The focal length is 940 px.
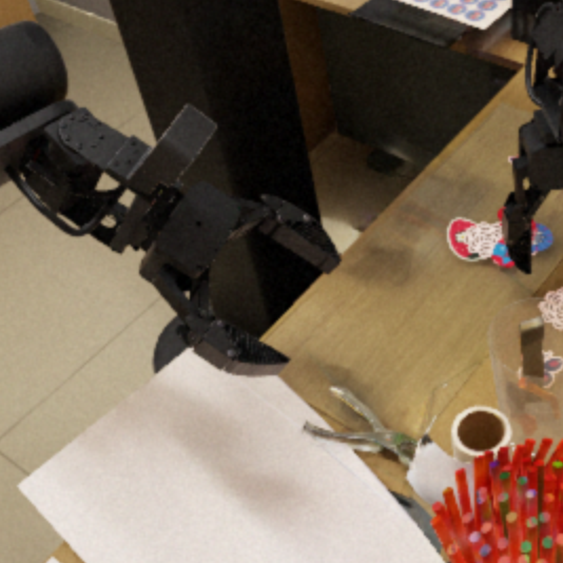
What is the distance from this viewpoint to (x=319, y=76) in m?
2.345

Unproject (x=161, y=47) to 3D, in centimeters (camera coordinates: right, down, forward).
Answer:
(-14.7, -29.3, 118.4)

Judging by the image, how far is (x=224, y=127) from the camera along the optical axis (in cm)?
122.4

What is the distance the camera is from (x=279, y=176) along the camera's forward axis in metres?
1.351

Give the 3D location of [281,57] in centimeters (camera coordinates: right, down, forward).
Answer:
(0.0, -29.9, 124.6)

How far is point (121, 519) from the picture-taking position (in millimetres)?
907

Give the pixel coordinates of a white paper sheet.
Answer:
[273,551]

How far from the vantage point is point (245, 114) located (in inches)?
48.81

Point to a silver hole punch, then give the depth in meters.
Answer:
(374,443), 0.903 meters

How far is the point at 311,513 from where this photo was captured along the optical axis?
34.32 inches

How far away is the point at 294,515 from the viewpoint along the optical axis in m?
0.874

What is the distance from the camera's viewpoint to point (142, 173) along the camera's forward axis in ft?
2.386
